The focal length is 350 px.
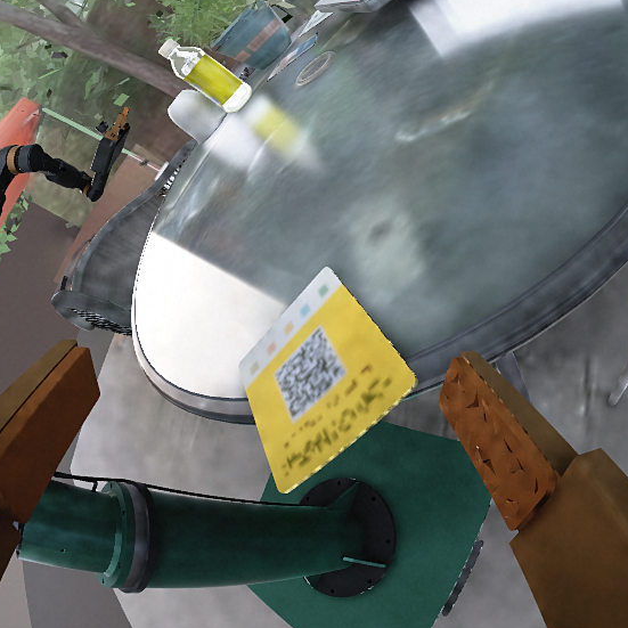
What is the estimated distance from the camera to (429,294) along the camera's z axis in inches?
5.32

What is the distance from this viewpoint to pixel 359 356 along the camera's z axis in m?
0.142

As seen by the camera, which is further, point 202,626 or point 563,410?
point 202,626

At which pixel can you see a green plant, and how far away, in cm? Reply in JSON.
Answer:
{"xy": [258, 26], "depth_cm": 46.3}

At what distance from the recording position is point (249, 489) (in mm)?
1118

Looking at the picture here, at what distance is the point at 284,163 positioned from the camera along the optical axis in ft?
0.925

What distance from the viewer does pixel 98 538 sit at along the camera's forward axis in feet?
0.809

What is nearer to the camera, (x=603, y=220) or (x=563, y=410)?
(x=603, y=220)

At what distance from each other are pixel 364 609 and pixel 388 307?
0.634 meters

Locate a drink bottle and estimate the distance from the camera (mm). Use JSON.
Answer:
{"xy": [194, 60], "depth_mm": 422}

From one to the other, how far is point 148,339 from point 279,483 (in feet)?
0.839

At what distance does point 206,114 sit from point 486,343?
0.630 metres

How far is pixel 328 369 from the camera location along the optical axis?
15.0 centimetres

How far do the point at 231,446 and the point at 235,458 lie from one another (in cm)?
6.1

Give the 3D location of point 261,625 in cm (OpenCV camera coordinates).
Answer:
(-13.2, 101.3, 79.5)

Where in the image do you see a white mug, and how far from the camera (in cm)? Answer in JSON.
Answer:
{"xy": [200, 112], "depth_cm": 53.7}

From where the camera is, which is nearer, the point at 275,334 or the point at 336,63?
the point at 275,334

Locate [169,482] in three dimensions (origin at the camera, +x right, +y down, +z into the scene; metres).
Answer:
(-0.696, 0.843, 1.465)

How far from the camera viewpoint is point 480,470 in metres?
0.053

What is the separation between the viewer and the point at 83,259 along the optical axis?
36.77 inches

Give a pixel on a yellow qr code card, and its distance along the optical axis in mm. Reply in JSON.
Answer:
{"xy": [291, 394], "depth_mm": 159}
